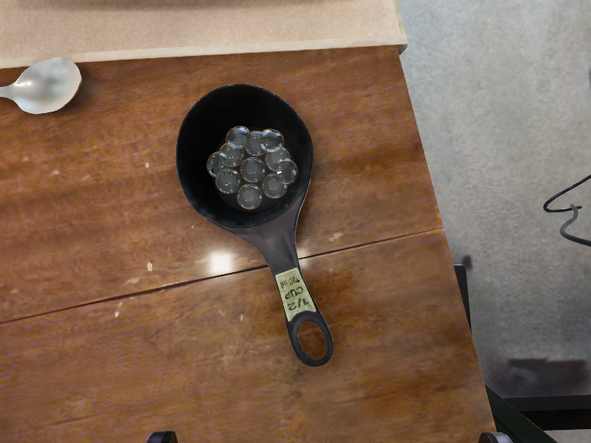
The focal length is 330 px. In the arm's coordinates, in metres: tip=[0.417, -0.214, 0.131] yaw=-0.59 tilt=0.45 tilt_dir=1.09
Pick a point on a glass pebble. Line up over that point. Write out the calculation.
Glass pebble: at (249, 172)
Spot straight below the gripper: (318, 328)
Gap right in the picture ≈ -0.046 m
Gap up in the picture ≈ 0.104 m
Picture right, in the arm's axes = (cos(yaw), sin(yaw)) = (cos(-0.59), sin(-0.59)) = (0.831, -0.556)
Picture up, in the arm's axes = (-sin(yaw), cos(yaw)) = (0.556, 0.831)
Move = gap right × picture right + gap up × picture up = -0.046 × (0.831, -0.556) + 0.104 × (0.556, 0.831) = (0.020, 0.112) m
New position = tip + move = (0.417, -0.214) + (0.020, 0.112) = (0.437, -0.102) m
Distance to move = √(0.020² + 0.112²) = 0.114 m
Lined up to begin with (within 0.02 m)? 0.114 ≥ 0.02, so no
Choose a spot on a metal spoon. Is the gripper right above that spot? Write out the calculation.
Metal spoon: at (55, 75)
Spot straight below the gripper: (318, 328)
Gap right in the picture ≈ -0.189 m
Gap up in the picture ≈ 0.177 m
Picture right, in the arm's axes = (cos(yaw), sin(yaw)) = (cos(-0.59), sin(-0.59)) = (0.831, -0.556)
Picture up, in the arm's axes = (-sin(yaw), cos(yaw)) = (0.556, 0.831)
Move = gap right × picture right + gap up × picture up = -0.189 × (0.831, -0.556) + 0.177 × (0.556, 0.831) = (-0.059, 0.252) m
New position = tip + move = (0.417, -0.214) + (-0.059, 0.252) = (0.358, 0.038) m
Distance to move = √((-0.059)² + 0.252²) = 0.259 m
Lined up (within 0.02 m)? 0.259 ≥ 0.02, so no
